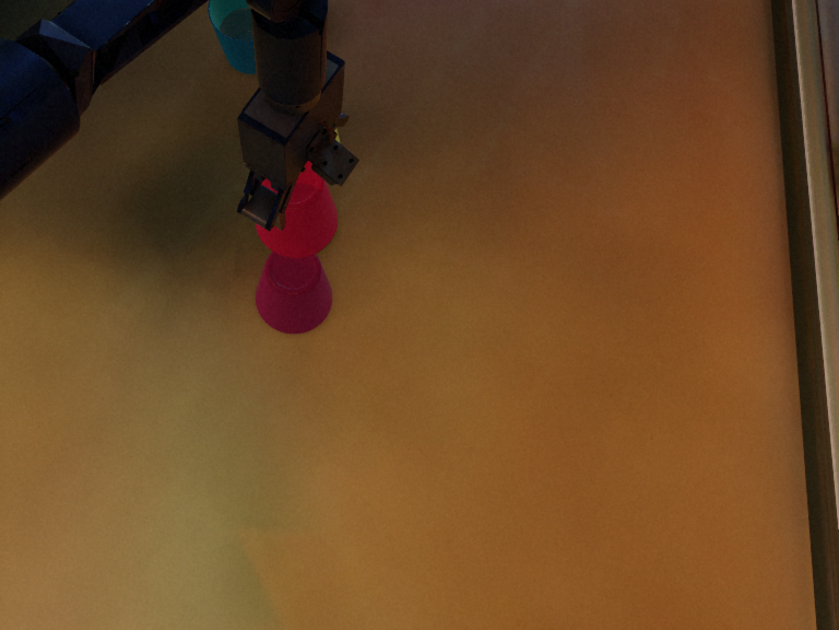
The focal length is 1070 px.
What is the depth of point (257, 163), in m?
0.813
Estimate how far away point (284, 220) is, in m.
0.920
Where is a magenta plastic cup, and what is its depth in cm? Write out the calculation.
Location: (280, 295)
Opposite edges: (255, 291), (332, 295)
Size in pixels = √((332 - 255)² + (295 - 291)²) = 77 px
Real size ≈ 7.5 cm
Distance from the camera = focal length × real size / size in pixels = 1070 × 7.5 / 77 = 104.2 cm
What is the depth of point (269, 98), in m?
0.751
